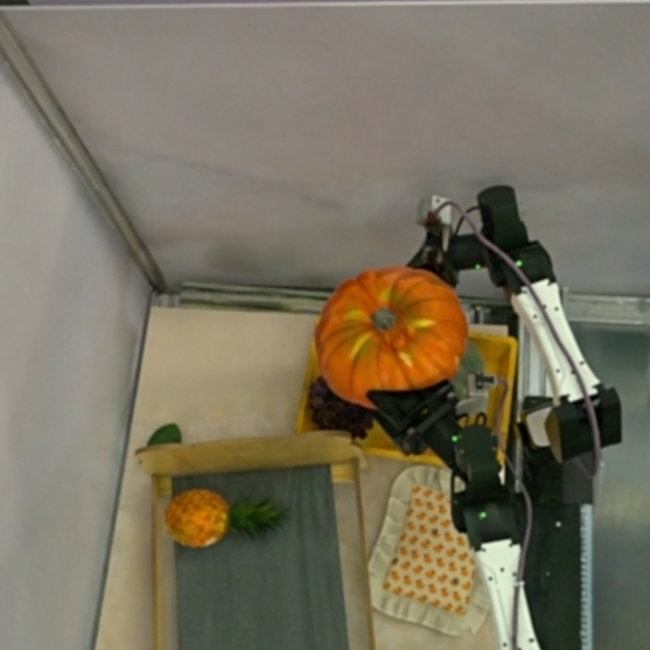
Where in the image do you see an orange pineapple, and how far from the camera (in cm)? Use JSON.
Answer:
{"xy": [209, 517], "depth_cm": 168.6}

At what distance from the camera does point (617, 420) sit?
1.419m

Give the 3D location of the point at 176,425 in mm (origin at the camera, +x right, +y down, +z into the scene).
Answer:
(-279, 189, 1879)

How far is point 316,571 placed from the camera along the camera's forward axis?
1729 mm

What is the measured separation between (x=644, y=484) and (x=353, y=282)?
67.1cm

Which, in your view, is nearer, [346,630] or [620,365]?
[346,630]

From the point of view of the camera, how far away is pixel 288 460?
1.751 m

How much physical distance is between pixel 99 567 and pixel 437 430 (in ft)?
2.465

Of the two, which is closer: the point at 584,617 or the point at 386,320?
the point at 386,320

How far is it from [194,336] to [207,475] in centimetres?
31.1

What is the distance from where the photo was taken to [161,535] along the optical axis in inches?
70.22

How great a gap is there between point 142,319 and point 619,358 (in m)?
0.922

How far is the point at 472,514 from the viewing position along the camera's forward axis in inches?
54.91

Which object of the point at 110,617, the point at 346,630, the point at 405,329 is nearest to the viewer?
the point at 405,329

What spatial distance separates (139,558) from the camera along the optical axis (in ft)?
6.019

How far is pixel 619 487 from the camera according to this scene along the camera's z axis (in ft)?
5.929

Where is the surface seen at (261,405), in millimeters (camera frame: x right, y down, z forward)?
(-121, 154, 1918)

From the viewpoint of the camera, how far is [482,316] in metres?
1.969

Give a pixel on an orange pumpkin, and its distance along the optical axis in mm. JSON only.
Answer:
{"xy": [364, 347], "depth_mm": 1502}
